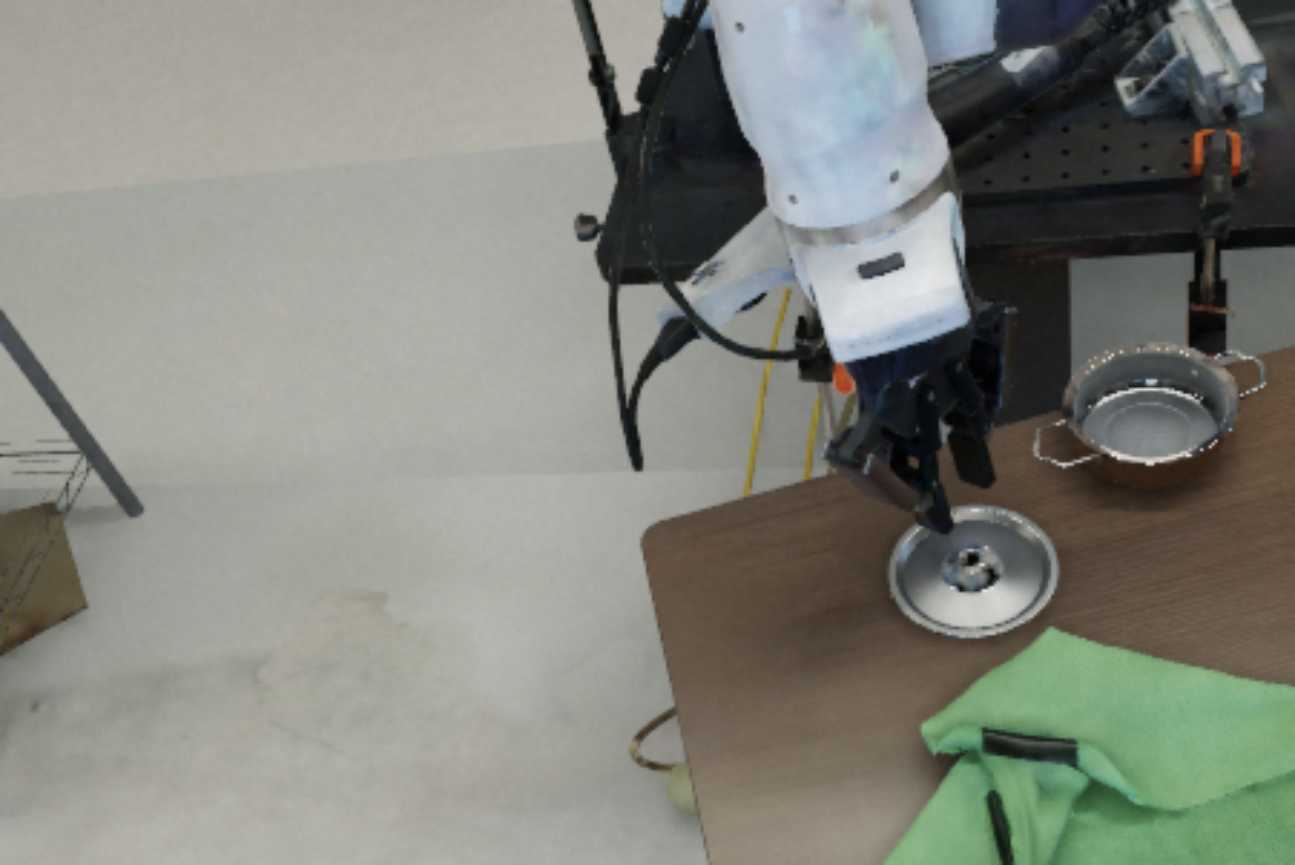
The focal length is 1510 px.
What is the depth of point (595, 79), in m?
1.13
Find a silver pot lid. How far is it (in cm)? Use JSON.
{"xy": [931, 587], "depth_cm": 89.3}
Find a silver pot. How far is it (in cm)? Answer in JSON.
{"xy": [1181, 389], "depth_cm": 93.9}
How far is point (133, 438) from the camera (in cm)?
232.8
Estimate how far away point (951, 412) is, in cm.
85.3
